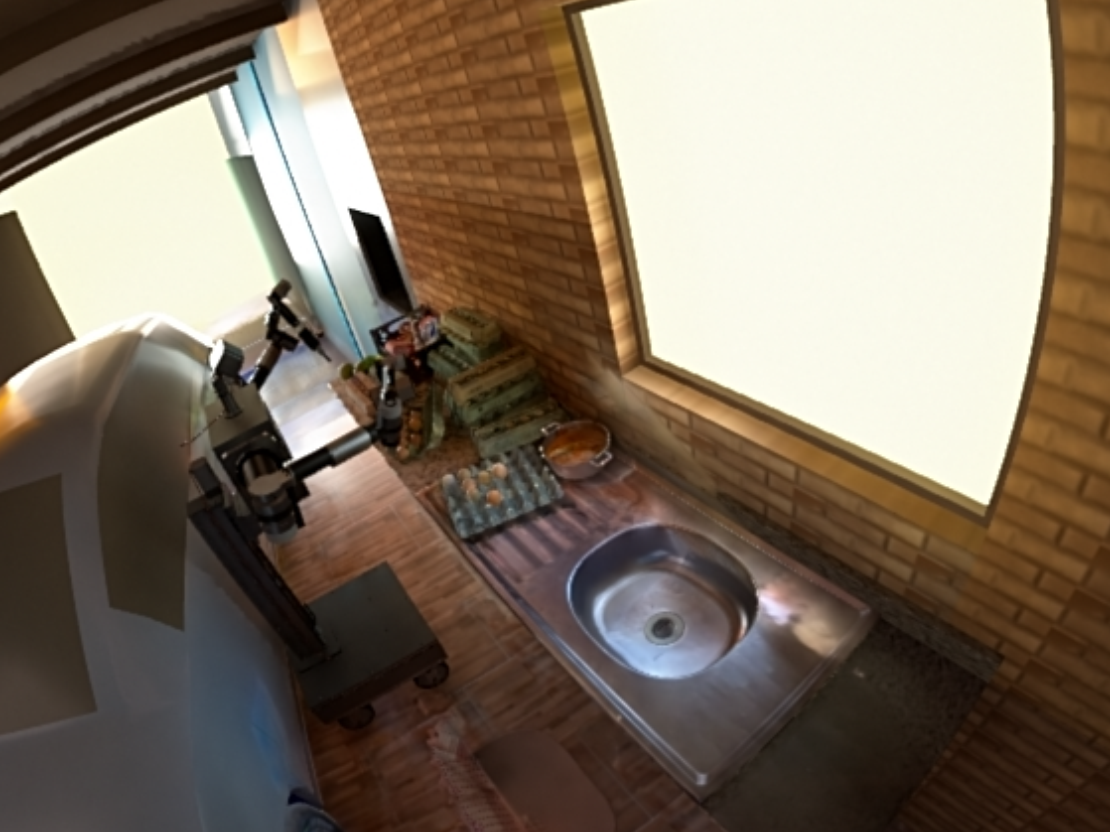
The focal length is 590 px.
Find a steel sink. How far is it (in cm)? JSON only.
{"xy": [731, 660], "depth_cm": 99.5}
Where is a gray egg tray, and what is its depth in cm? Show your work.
Pixel: (525, 467)
Endpoints: (448, 509), (547, 468)
Span in the image = sqrt((547 - 448)**2 + (509 - 468)**2) = 107 px
True span ~ 30.4 cm
Depth = focal length * true span / span in the image = 590 * 30.4 / 107 = 167.6 cm
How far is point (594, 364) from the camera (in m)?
1.62
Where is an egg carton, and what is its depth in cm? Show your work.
Pixel: (493, 439)
Endpoints: (476, 448), (563, 412)
Span in the image = sqrt((563 - 476)**2 + (448 - 412)**2) = 94 px
True span ~ 28.8 cm
Depth = focal length * true span / span in the image = 590 * 28.8 / 94 = 180.8 cm
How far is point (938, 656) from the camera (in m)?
0.80
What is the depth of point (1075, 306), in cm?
46.4
